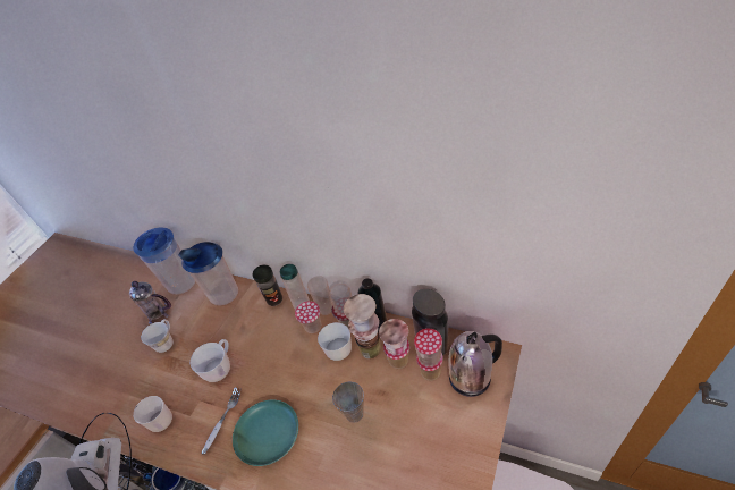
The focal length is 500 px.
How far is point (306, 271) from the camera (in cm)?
165.6
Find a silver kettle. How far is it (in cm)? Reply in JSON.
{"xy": [473, 351], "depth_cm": 133.1}
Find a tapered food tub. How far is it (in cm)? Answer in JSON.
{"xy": [362, 313], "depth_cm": 140.2}
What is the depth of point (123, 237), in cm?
191.7
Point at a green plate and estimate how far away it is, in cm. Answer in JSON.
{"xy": [268, 439], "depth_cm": 142.1}
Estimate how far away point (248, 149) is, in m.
1.300
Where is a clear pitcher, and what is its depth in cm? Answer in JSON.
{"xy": [221, 281], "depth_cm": 168.0}
